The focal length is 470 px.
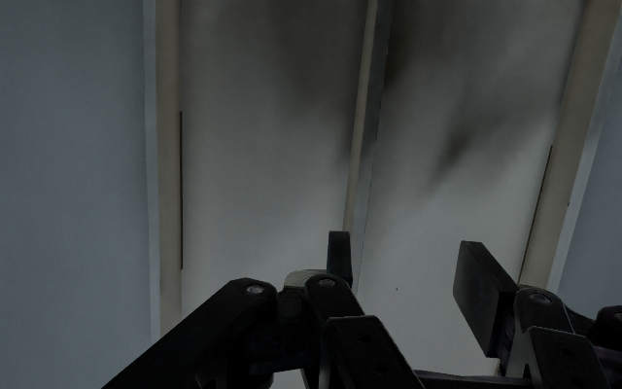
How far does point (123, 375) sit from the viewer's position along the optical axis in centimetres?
8.5

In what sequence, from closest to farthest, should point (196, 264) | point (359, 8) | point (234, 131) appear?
point (359, 8)
point (234, 131)
point (196, 264)

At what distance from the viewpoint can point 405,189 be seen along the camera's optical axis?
0.734 feet

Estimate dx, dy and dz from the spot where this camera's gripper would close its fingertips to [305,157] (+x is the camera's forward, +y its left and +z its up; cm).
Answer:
(5.3, 3.5, 4.1)

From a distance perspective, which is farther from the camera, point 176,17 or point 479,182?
point 479,182

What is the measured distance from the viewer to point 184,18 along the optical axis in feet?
0.673

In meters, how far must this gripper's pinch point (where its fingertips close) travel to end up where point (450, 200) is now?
0.068

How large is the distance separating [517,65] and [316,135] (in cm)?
9.2

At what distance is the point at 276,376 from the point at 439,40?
19.2cm

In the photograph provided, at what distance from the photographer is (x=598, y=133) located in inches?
7.23

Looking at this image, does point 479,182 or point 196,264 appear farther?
point 196,264

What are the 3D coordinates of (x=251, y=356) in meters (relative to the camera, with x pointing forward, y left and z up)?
(0.118, 0.015, -0.040)

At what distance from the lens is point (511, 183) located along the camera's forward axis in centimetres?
22.0

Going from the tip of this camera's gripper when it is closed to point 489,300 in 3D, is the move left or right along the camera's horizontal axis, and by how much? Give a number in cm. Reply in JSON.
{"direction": "right", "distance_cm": 1.9}

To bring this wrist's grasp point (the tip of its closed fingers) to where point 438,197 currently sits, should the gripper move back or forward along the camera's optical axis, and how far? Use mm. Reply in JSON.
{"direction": "forward", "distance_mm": 55}

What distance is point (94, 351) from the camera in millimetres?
267

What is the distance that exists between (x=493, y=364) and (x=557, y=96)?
0.461ft

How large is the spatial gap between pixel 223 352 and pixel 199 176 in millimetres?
140

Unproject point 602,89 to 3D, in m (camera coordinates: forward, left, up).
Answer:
(0.178, -0.110, 0.039)

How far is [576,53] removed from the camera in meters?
0.197

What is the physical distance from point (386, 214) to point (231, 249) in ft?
0.259

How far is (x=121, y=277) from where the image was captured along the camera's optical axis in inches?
9.88

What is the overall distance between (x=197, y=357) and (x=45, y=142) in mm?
184

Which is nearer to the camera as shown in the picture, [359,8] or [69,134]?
[359,8]

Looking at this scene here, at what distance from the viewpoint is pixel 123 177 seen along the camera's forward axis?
0.233m

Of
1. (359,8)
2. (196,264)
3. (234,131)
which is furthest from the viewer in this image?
(196,264)

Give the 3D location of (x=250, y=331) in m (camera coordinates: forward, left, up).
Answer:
(0.113, 0.015, -0.033)
